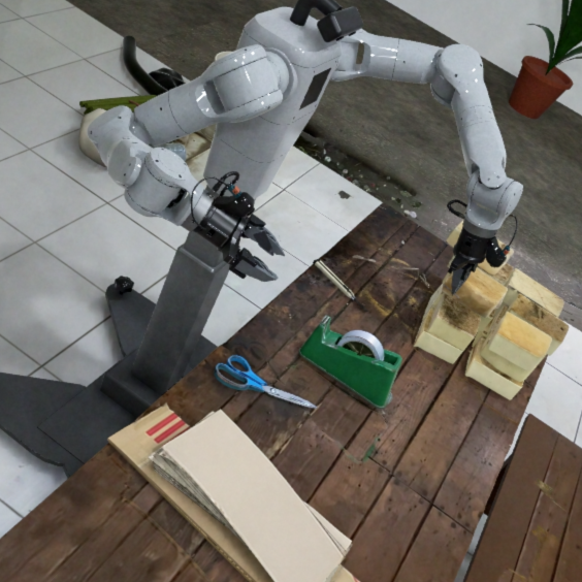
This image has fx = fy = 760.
Checking: how far is the cream foam block at x=452, y=323 from my camera right now? 5.7 ft.
Is the pale block at x=553, y=305 nearer to the camera than the green tape dispenser at x=341, y=362, or the other way round? The green tape dispenser.
What's the camera's distance to the round-cornered block at x=516, y=334? 5.6 ft.
